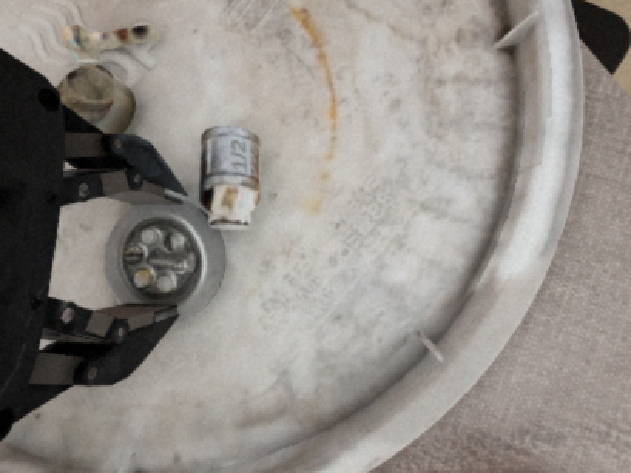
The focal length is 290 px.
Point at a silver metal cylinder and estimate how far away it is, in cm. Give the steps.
Pixel: (219, 194)
Endpoints: (229, 126), (229, 229)
Apparent size = 229 - 126 = 103 px
Physical size ~ 4.9 cm
Depth = focal length * physical size / apparent size = 290 * 4.9 / 103 = 13.8 cm
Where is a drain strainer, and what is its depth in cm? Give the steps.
Pixel: (158, 238)
Endpoints: (108, 237), (223, 276)
Apparent size = sqrt((223 - 108)**2 + (276 - 237)**2) = 121 px
Physical size ~ 6.5 cm
Depth = focal length * physical size / apparent size = 290 * 6.5 / 121 = 15.6 cm
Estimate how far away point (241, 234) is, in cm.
16.2
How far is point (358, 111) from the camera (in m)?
0.159
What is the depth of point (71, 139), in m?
0.095
